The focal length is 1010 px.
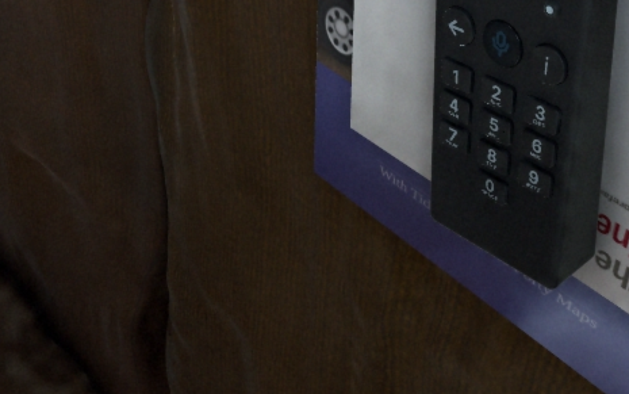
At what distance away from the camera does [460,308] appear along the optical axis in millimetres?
388

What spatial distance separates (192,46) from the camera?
0.44 meters

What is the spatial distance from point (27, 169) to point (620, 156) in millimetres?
513

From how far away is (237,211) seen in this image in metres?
0.48

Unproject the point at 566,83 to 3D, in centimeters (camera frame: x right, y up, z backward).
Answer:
(5.8, 2.6, -23.3)

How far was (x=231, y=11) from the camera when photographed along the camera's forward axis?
41.3 cm

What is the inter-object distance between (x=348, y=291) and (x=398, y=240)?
0.158 feet

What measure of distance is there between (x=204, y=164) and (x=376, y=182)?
0.520 ft

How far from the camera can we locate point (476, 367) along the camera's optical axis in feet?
1.27

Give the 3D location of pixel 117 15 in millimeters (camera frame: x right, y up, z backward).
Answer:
(-105, 96, -533)

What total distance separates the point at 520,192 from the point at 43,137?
435mm

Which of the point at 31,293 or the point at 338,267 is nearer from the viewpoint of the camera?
the point at 338,267

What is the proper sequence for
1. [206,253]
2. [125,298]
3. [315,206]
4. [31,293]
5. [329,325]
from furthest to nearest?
[31,293], [125,298], [206,253], [329,325], [315,206]

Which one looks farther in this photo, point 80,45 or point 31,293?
point 31,293

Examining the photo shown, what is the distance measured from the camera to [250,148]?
1.465 feet

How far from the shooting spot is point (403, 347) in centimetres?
42.5

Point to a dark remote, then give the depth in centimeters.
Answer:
(514,41), 23.8 centimeters

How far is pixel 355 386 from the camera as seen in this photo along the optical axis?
18.06 inches
